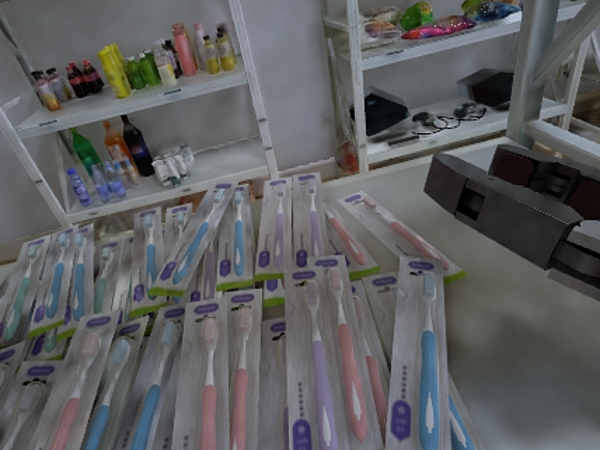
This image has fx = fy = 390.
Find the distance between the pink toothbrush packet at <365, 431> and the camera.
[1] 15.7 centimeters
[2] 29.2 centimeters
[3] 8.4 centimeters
[2] 29.2 centimeters
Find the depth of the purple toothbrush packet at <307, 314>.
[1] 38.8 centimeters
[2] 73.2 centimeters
[1] 38.8 centimeters
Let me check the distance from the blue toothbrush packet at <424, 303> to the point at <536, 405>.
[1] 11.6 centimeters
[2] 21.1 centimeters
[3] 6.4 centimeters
[1] 11.6 centimeters
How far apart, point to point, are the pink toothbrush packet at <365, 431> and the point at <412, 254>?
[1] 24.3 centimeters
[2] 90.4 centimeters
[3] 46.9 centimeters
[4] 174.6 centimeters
[1] 24.3 centimeters
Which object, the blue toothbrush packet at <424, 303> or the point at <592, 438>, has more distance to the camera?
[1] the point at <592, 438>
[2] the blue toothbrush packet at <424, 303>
[2] the blue toothbrush packet at <424, 303>
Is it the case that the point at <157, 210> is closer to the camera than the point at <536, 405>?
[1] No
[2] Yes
[1] No
